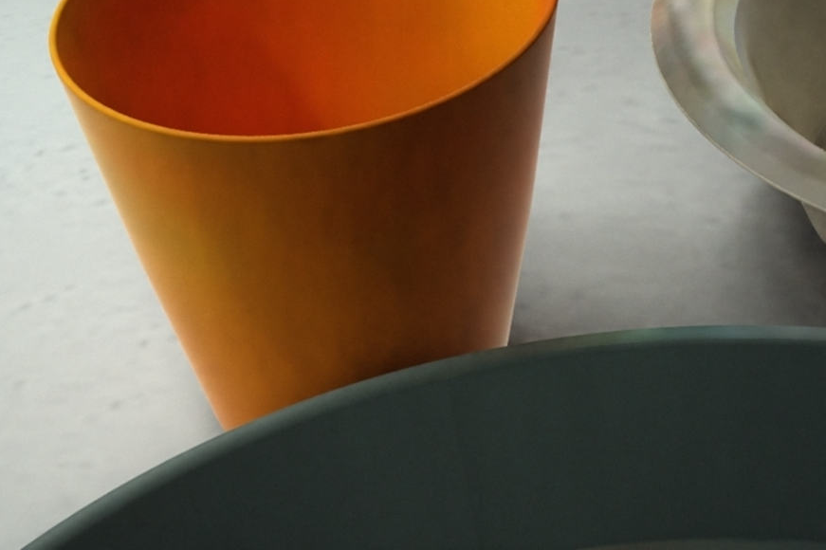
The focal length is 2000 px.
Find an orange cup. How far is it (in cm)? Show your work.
Position in the image: (291, 184)
Edge pixels: (112, 200), (549, 66)
Span in pixels = √((549 - 112)² + (200 - 66)²) = 457 px
Physical span ≈ 6.9 cm
Depth = focal length × physical span / span in pixels = 2000 × 6.9 / 457 = 30.2 cm
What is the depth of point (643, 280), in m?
0.368
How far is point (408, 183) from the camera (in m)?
0.288
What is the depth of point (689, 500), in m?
0.299
